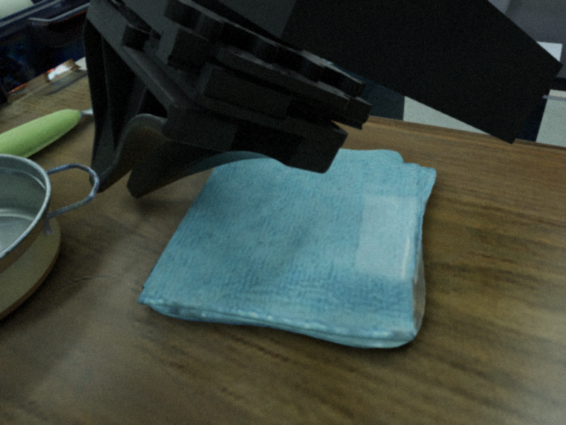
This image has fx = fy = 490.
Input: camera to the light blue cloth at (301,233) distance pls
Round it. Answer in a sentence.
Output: The estimated depth of the light blue cloth at (301,233) from the camera is 21 centimetres.
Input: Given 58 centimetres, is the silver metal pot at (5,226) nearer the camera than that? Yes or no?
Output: yes
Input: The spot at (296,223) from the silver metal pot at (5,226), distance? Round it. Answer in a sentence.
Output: The distance from the spot at (296,223) to the silver metal pot at (5,226) is 14 centimetres.
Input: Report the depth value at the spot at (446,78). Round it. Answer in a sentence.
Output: From the lens, the spot at (446,78) is about 11 centimetres away.
